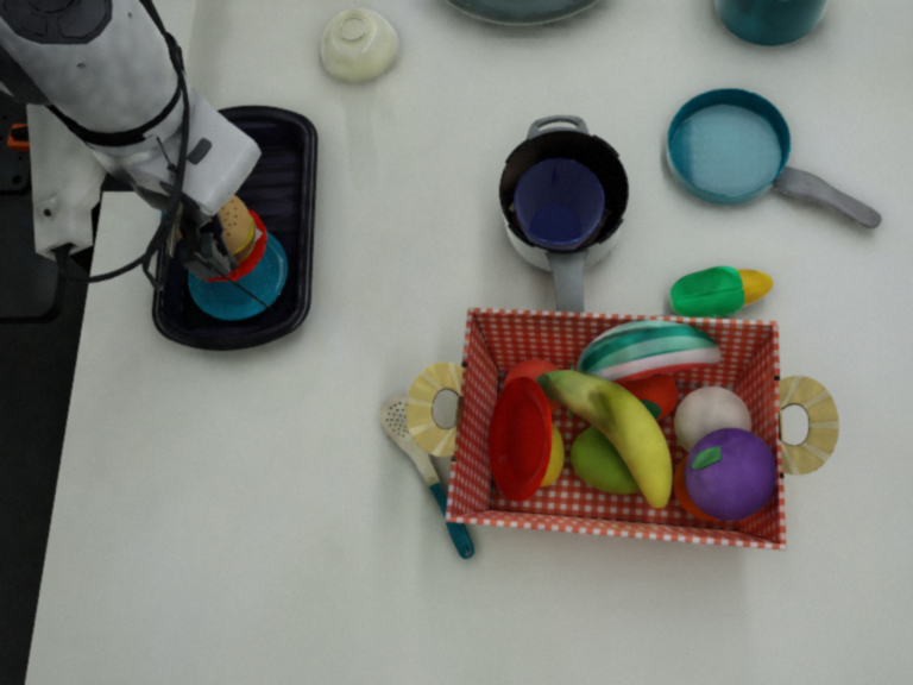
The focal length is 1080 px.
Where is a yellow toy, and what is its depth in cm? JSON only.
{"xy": [568, 384], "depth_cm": 88.3}
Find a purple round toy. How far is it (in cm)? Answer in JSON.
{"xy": [731, 462], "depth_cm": 81.8}
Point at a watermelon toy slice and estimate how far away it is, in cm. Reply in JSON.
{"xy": [633, 357], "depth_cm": 87.0}
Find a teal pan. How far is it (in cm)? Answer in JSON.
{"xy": [745, 140], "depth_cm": 103.3}
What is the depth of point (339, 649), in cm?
92.7
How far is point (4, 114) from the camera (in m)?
1.170
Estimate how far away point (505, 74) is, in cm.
109.4
